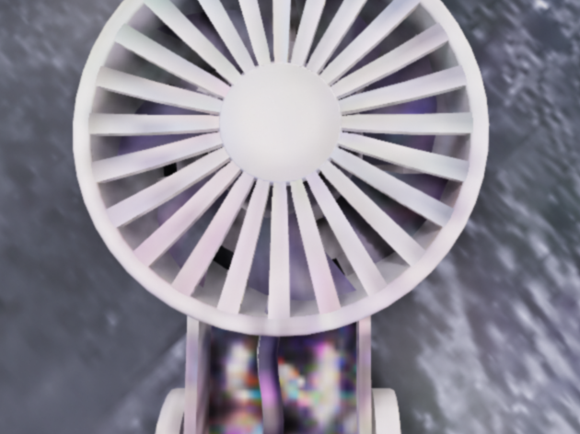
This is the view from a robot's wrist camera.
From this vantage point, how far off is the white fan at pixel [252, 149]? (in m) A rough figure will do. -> 0.10 meters
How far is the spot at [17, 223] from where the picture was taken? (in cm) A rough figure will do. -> 15 centimeters
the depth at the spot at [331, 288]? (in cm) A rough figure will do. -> 10 centimeters
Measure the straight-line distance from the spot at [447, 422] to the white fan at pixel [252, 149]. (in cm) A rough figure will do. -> 7 centimeters
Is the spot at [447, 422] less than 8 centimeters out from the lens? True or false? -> False
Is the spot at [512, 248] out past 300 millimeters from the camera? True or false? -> False
